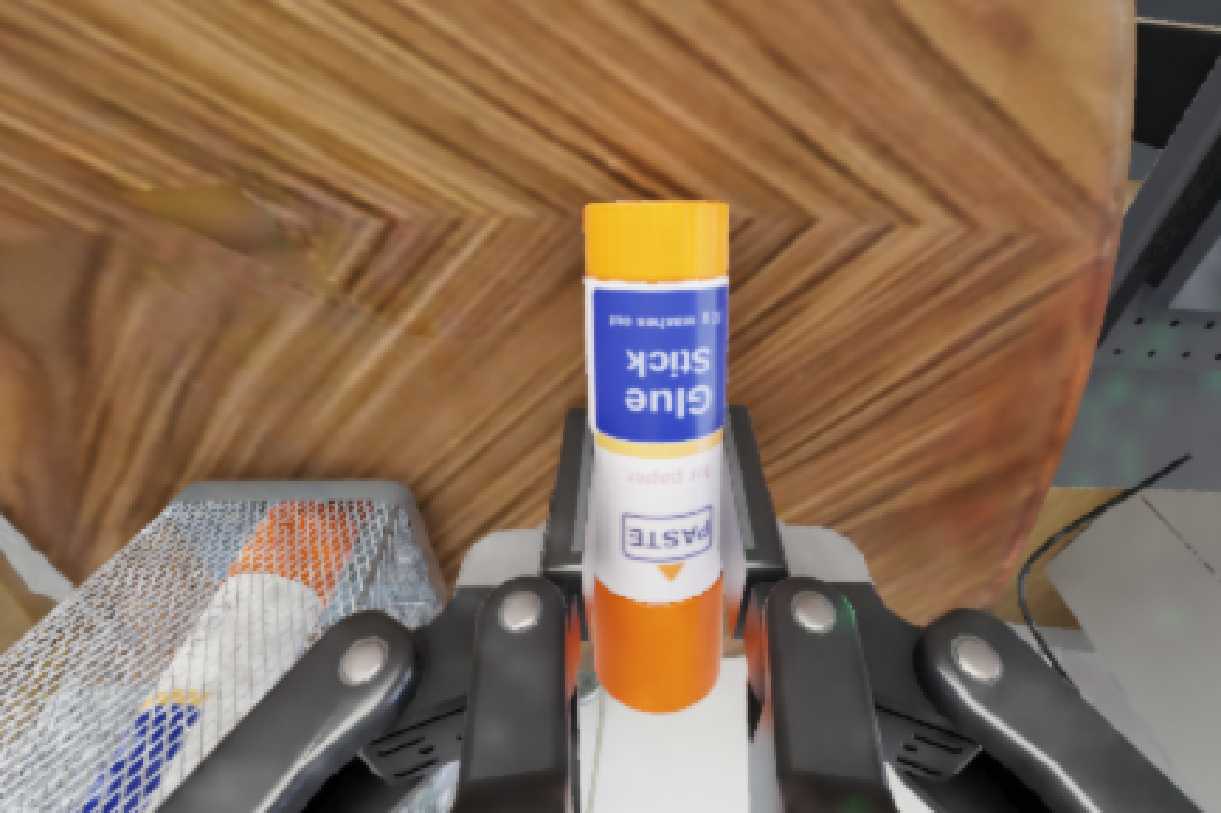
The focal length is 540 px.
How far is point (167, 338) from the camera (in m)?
0.136
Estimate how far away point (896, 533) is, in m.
0.185
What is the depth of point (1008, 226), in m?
0.121
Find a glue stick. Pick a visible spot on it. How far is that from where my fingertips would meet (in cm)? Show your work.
Where the fingertips would meet: at (656, 439), depth ≈ 11.6 cm
Glue stick: at (634, 279), depth ≈ 8.9 cm
Forward = object depth - fingertip depth = 8.9 - 11.6 = -2.7 cm
Right of the fingertips ≈ -0.4 cm
Down from the fingertips ≈ -3.1 cm
Total distance = sqrt(forward^2 + right^2 + down^2) = sqrt((-2.7)^2 + (-0.4)^2 + (-3.1)^2) = 4.1 cm
